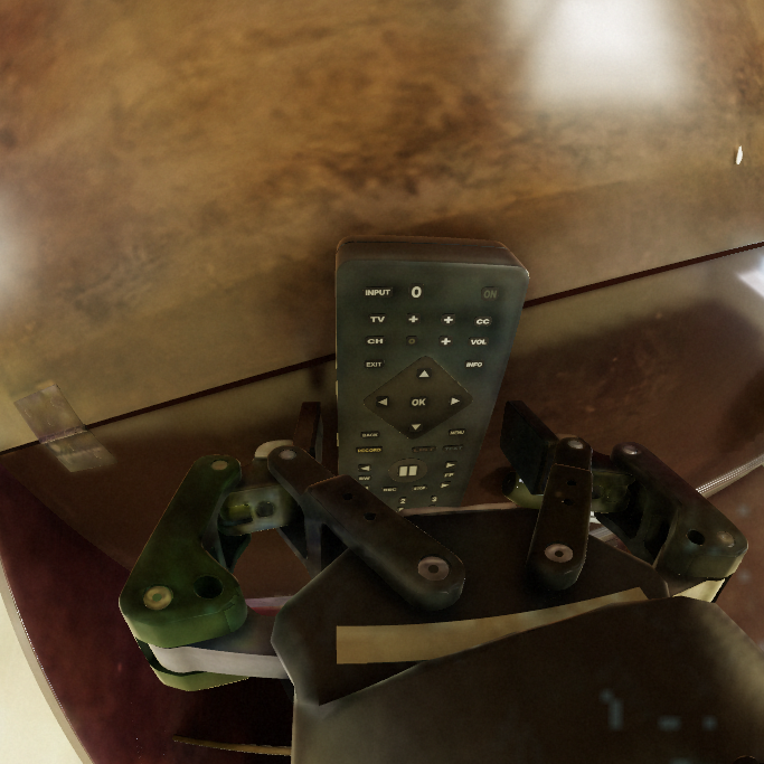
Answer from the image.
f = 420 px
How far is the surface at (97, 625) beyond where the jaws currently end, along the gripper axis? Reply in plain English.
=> The forward distance from the fingertips along the gripper's axis to the surface at (97, 625) is 0.8 centimeters.
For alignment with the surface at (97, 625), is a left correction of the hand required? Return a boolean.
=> True
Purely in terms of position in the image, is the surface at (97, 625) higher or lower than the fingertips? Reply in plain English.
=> The surface at (97, 625) is lower in the image.
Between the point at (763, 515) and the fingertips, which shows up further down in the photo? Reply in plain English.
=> In the photo, the point at (763, 515) appears further down.
